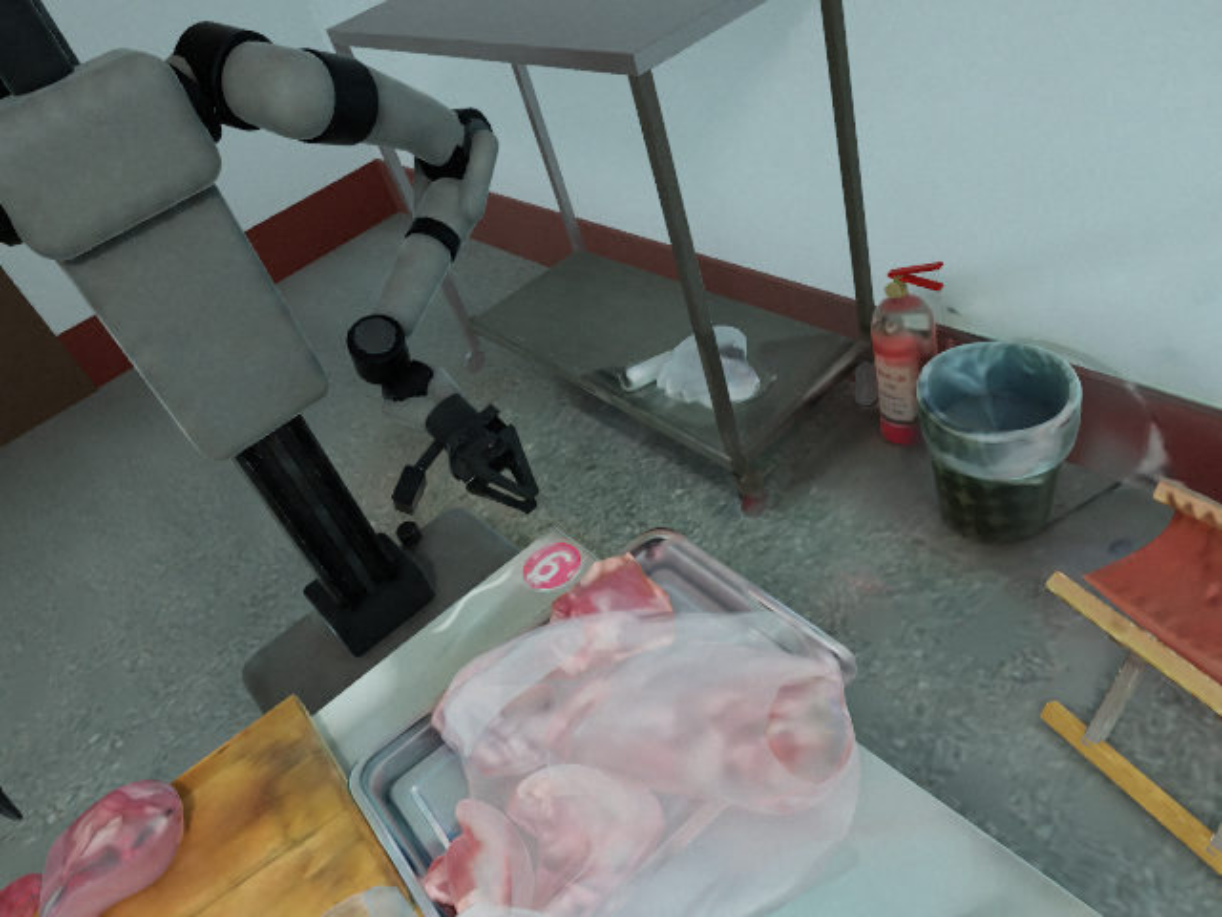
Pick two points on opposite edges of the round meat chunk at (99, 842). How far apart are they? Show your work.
Real size ≈ 9.9 cm
Edges: (79, 815), (136, 891)
Apparent size = √((136 − 79)² + (891 − 815)²) = 95 px
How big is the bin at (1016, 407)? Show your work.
Real size ≈ 32.3 cm
Edges: (999, 342), (999, 542)
Apparent size = 542 − 342 = 200 px
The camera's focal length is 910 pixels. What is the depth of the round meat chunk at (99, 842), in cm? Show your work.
Depth = focal length × real size ÷ apparent size = 910 × 9.9 ÷ 95 = 94.8 cm
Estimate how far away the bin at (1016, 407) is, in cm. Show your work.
Depth = focal length × real size ÷ apparent size = 910 × 32.3 ÷ 200 = 147.0 cm
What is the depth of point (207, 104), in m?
0.89
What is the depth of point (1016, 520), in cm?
144.8
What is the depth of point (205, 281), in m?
0.96
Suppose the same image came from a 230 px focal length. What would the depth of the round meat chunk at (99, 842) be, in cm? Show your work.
Depth = focal length × real size ÷ apparent size = 230 × 9.9 ÷ 95 = 24.0 cm
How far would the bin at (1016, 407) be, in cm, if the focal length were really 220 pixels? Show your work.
Depth = focal length × real size ÷ apparent size = 220 × 32.3 ÷ 200 = 35.5 cm
